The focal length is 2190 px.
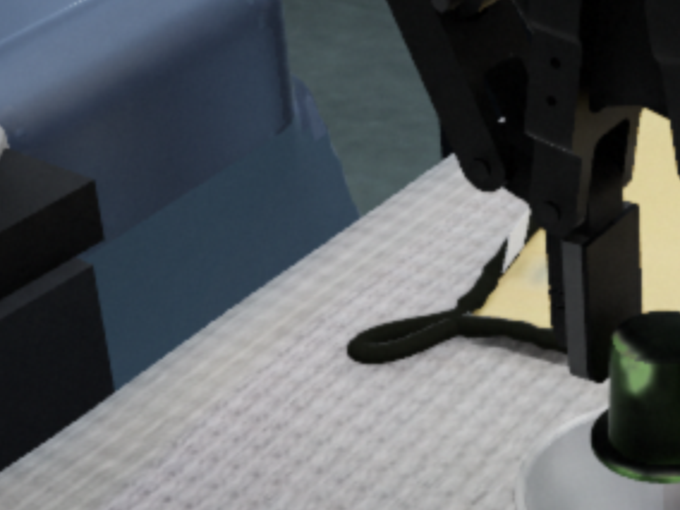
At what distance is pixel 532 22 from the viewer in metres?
0.443

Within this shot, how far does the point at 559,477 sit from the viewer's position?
1.727 ft

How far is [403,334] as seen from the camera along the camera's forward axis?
0.719 m

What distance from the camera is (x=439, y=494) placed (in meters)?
0.648

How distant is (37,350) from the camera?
0.781m

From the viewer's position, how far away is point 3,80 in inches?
34.30

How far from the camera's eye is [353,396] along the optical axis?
695mm

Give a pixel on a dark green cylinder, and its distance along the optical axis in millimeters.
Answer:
(652, 369), 472 millimeters

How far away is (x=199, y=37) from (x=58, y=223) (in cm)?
17.8

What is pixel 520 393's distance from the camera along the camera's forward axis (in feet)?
2.257

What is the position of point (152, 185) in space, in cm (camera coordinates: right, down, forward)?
(-8.0, -2.9, 93.7)

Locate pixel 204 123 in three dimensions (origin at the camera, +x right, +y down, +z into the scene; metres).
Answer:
(-0.058, -0.057, 0.955)
